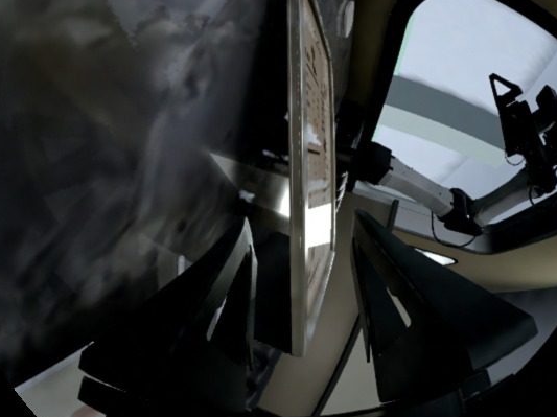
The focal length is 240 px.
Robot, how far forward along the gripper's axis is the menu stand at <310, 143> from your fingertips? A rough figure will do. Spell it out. Nine centimetres
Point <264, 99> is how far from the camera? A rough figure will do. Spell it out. Nineteen centimetres
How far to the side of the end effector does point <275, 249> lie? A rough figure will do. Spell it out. Left: two centimetres
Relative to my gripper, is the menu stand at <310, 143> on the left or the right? Right
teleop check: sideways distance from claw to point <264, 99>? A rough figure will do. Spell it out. Left: two centimetres
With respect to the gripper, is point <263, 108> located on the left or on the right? Left
